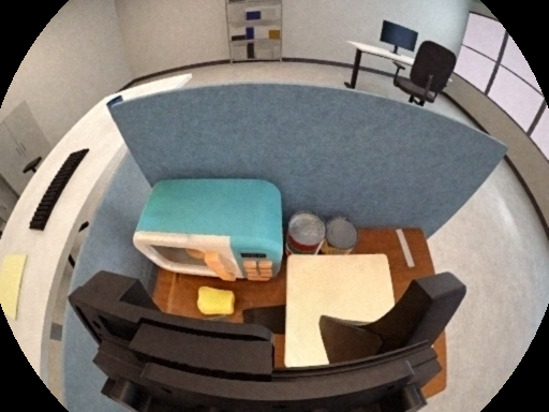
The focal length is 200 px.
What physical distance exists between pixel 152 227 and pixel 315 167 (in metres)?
0.24

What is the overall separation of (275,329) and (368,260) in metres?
0.19

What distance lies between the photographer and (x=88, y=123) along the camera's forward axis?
682mm

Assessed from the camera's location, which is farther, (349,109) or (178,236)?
(178,236)

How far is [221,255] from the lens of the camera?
9.95 inches

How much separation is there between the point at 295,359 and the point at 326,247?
20.2cm

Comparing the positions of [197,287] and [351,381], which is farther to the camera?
[197,287]

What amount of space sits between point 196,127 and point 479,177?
0.51 meters

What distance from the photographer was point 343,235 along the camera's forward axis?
334 mm

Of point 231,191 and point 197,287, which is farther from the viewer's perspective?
point 197,287

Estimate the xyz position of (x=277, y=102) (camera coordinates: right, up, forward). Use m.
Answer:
(0.003, 0.111, 0.196)

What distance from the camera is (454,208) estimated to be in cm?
33.5

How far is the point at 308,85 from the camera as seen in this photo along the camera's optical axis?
0.18 m

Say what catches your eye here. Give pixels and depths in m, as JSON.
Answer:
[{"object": "computer keyboard", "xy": [60, 186], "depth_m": 0.390}, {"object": "teal toy", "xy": [241, 247], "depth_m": 0.224}, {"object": "yellow toy bell pepper", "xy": [223, 304], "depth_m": 0.278}]

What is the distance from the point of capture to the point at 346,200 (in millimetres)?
329

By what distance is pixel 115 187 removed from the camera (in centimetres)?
30.5

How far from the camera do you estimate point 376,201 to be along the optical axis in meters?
0.33

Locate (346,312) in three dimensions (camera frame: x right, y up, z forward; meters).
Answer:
(0.090, -0.133, 0.214)
